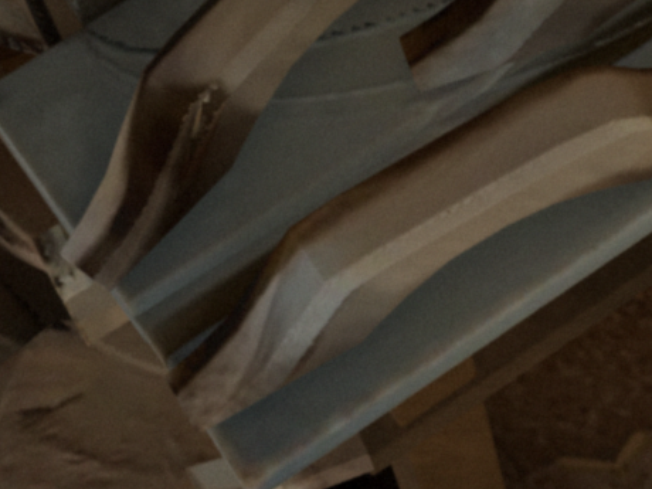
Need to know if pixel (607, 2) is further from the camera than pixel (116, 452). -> Nope
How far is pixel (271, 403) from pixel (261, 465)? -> ~18 millimeters
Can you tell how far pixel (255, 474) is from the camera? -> Roughly 560 millimeters from the viewpoint.
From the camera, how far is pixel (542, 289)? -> I'd estimate 576 millimeters.
